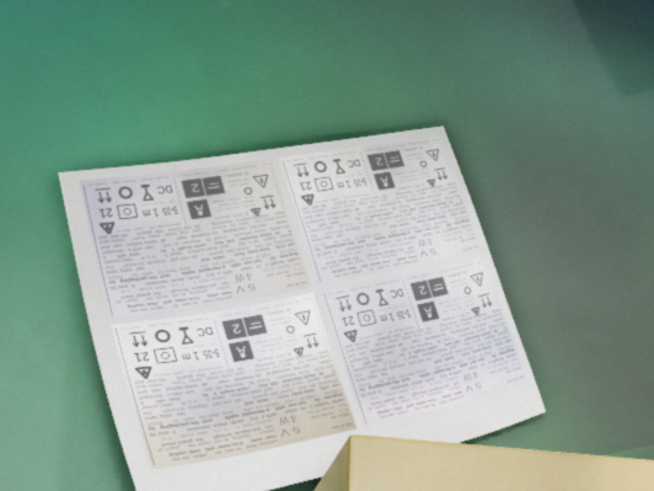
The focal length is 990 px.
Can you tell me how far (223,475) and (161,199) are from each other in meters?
0.122

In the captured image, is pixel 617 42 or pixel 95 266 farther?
pixel 617 42

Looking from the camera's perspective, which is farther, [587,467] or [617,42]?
[617,42]

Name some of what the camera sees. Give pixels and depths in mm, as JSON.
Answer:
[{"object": "white label sheet", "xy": [282, 473], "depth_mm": 365}]

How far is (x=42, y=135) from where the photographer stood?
42.9 centimetres

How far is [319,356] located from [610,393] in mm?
132

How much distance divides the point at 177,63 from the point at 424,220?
0.136 metres

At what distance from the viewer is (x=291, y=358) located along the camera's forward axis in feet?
1.283

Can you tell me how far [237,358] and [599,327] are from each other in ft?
0.547

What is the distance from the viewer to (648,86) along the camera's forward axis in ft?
1.713

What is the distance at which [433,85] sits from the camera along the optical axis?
0.490 metres

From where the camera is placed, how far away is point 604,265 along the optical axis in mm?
457

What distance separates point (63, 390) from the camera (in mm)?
376

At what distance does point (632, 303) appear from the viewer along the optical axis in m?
0.449

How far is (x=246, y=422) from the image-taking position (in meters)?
0.372

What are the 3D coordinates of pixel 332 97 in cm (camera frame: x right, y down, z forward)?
(0.3, -7.0, 47.3)

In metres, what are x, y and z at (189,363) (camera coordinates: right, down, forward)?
(-0.052, 0.045, 0.382)

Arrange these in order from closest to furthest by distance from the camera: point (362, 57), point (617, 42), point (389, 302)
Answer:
1. point (389, 302)
2. point (362, 57)
3. point (617, 42)
